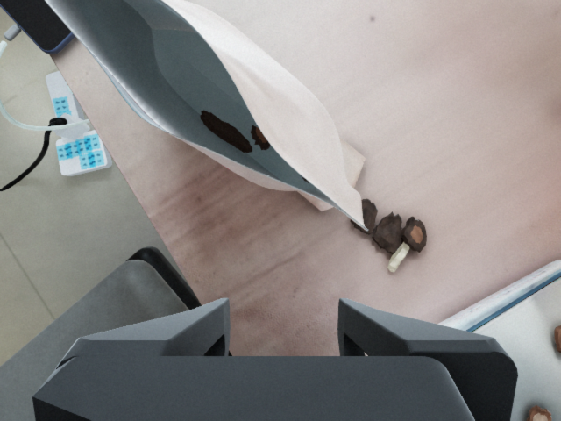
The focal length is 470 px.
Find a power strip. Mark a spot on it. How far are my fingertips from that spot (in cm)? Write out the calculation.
Where the fingertips would meet: pixel (283, 315), depth ≈ 16.5 cm
Power strip: pixel (77, 160), depth ≈ 95.3 cm
Forward = object depth - fingertip depth = 95.3 - 16.5 = 78.8 cm
Right of the fingertips ≈ -41.1 cm
Down from the fingertips ≈ -13.8 cm
Distance = √(forward² + right² + down²) = √(78.8² + (-41.1)² + (-13.8)²) = 89.9 cm
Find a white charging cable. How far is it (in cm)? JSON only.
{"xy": [67, 125], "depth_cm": 61.3}
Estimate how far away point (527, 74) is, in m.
0.384
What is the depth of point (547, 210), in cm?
38.7
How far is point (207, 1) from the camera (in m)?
0.387
